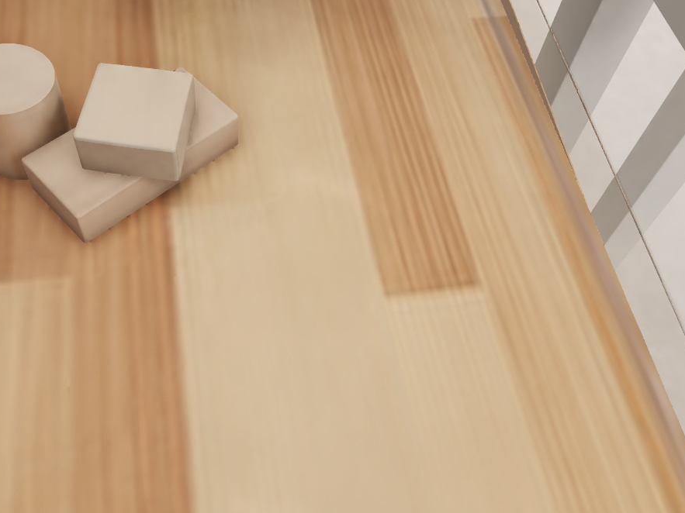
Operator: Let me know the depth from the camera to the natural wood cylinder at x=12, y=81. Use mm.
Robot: 214 mm
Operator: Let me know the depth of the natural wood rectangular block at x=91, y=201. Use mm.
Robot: 214 mm
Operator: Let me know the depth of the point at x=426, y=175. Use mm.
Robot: 249 mm
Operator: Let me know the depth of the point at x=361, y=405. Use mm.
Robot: 205 mm
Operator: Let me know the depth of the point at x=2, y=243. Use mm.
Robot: 219 mm
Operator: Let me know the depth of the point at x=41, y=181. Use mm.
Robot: 217 mm
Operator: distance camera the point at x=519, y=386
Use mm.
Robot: 213 mm
